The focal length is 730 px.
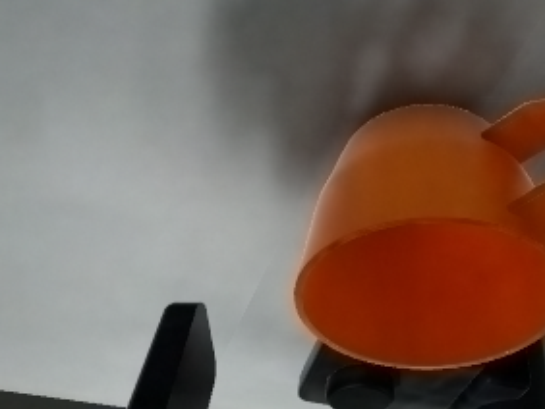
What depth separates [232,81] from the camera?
0.16 meters

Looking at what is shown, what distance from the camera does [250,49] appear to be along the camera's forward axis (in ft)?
0.50

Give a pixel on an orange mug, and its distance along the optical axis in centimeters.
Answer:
[401, 201], 12.9 centimeters

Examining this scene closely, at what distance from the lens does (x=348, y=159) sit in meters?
0.15

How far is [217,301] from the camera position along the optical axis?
0.23 metres

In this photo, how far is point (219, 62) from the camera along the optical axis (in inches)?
6.09

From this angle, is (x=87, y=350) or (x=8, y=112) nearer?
(x=8, y=112)

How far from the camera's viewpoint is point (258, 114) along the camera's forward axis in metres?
0.17

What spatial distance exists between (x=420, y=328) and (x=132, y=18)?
0.09m

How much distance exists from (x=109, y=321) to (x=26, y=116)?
0.288 ft

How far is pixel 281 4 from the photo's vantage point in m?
0.14

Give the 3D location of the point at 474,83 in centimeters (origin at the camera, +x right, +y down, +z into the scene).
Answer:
(4.3, -2.6, 15.0)

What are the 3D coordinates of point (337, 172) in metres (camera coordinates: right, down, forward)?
(0.014, -0.007, 0.151)

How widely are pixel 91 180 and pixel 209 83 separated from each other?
1.83 inches

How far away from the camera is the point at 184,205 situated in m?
0.19

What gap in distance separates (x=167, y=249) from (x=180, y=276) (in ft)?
0.04
